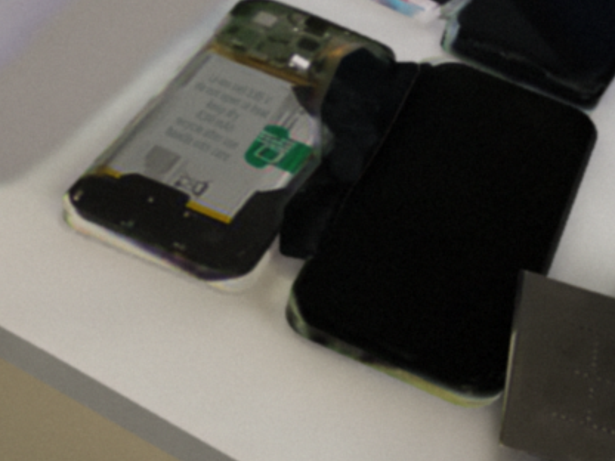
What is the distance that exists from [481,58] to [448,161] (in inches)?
3.30

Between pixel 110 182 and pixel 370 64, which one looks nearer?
pixel 110 182

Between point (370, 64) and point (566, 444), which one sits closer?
point (566, 444)

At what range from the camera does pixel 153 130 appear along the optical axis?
1.539 feet

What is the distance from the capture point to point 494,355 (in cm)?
41.2

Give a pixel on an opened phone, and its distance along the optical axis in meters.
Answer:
(225, 104), 0.484 meters

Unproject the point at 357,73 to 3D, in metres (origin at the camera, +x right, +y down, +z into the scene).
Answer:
(0.021, -0.065, 0.496)

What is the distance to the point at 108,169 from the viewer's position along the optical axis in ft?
1.483

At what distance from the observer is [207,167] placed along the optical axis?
0.458m

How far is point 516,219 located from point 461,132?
4.8 centimetres

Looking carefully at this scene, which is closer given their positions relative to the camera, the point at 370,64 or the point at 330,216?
the point at 330,216

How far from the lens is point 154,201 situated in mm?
443

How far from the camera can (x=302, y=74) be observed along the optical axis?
502mm

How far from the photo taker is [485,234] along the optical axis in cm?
44.8

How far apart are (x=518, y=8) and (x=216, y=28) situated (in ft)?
0.470

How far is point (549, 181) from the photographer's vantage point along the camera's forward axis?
0.471 meters

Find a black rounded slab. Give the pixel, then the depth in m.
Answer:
(475, 219), 0.452 m

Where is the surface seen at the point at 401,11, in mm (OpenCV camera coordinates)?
(44, -103, 559)

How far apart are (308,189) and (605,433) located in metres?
0.140
